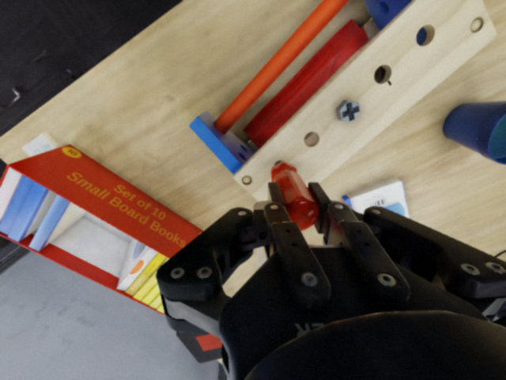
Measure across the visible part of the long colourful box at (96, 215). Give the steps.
Actual size: about 14.6 cm
Edges: (71, 269), (116, 174)
Size in pixels = sqrt((116 - 71)^2 + (269 - 174)^2) = 105 px
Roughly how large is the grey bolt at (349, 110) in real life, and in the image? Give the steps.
Actual size: about 2.1 cm
Edges: (336, 109), (360, 112)
Size in pixels = sqrt((360 - 336)^2 + (112 - 109)^2) = 24 px
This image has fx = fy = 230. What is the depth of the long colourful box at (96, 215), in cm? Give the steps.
Distance from the camera = focal length * actual size / size in pixels = 230 * 14.6 / 105 = 32.0 cm
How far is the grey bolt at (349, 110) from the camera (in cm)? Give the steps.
Distance from the camera = focal length * actual size / size in pixels = 230 * 2.1 / 24 = 20.1 cm
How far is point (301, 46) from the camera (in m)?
0.232
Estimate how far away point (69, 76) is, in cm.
100.5
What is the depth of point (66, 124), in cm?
32.5
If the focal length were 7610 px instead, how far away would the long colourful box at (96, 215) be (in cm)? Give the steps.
Distance from the camera = focal length * actual size / size in pixels = 7610 * 14.6 / 105 = 1058.2 cm
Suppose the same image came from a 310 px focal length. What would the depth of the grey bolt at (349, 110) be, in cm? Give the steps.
Distance from the camera = focal length * actual size / size in pixels = 310 * 2.1 / 24 = 27.1 cm
